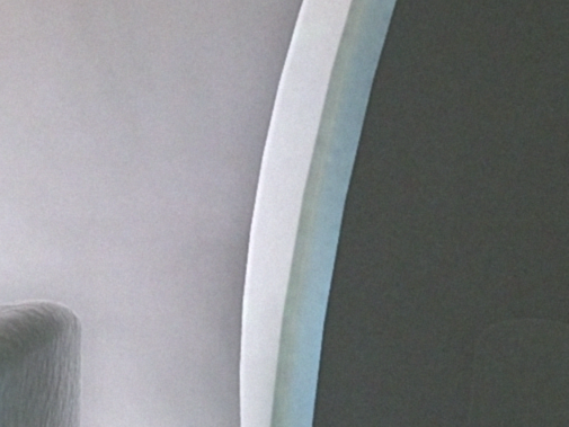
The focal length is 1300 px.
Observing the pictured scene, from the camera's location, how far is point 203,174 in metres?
0.146

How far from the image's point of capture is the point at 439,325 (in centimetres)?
14.3

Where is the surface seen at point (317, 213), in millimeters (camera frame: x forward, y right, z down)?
(81, 2, 0)

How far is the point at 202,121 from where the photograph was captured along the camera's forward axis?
14.5 centimetres

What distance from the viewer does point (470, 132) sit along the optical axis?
140 millimetres

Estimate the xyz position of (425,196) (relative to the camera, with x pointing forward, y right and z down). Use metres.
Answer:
(0.139, 0.015, -0.002)

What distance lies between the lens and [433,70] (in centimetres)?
13.6

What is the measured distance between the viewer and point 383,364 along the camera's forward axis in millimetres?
140

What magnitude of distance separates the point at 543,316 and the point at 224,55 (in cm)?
4.7

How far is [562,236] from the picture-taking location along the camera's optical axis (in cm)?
14.9

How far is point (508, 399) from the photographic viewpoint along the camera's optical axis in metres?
0.101

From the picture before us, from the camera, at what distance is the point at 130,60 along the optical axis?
14.0 cm

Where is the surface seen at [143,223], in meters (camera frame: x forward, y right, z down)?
(0.144, -0.016, 0.001)

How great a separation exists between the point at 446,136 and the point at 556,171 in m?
0.016
